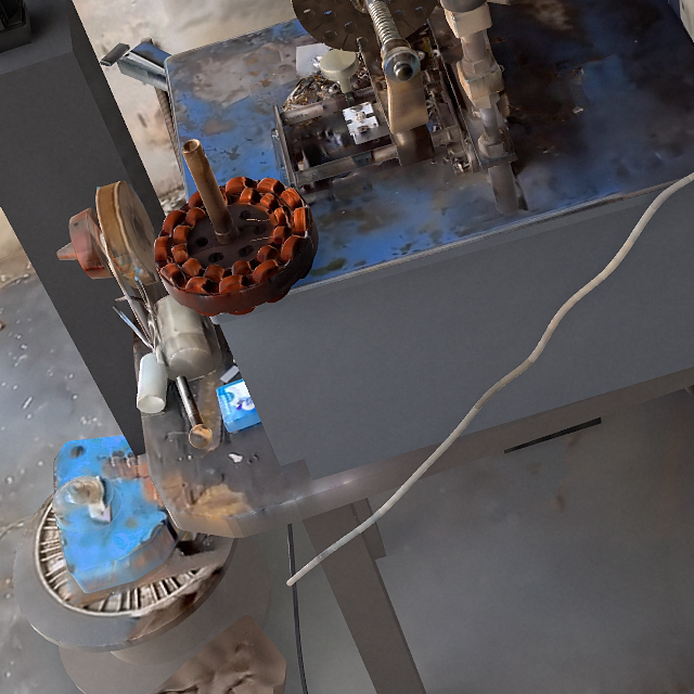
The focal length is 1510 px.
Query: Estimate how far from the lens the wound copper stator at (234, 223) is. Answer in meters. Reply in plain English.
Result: 1.19 m or so.
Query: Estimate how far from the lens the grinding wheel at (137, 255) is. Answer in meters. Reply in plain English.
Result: 1.49 m or so.
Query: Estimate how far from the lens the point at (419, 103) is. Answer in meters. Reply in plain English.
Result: 1.16 m or so.
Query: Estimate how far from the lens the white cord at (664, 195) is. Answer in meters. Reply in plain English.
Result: 1.17 m or so.
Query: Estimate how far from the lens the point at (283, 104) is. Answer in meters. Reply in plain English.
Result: 1.35 m or so.
